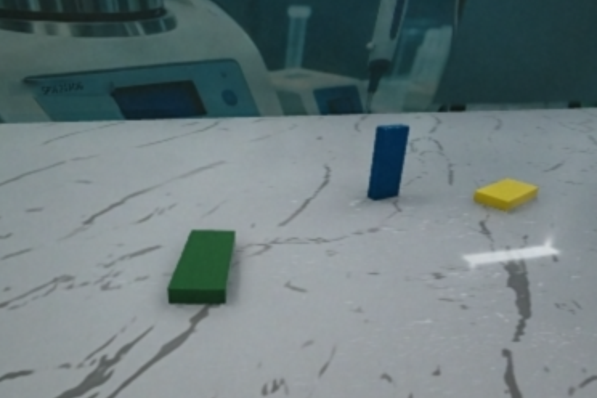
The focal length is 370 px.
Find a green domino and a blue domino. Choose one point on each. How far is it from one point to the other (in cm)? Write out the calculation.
Green domino: pixel (212, 254), depth ≈ 14.6 cm
Blue domino: pixel (392, 135), depth ≈ 20.8 cm
Offset in the image plane ≈ 10.6 cm
Depth offset = 20.8 - 14.6 = 6.2 cm
Total distance = sqrt(offset in the image plane^2 + depth offset^2) = sqrt(10.6^2 + 6.2^2) = 12.3 cm
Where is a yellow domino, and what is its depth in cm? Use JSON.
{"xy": [514, 190], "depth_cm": 22.9}
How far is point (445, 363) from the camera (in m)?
0.108
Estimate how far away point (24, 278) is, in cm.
13.9
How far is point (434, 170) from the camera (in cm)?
28.4
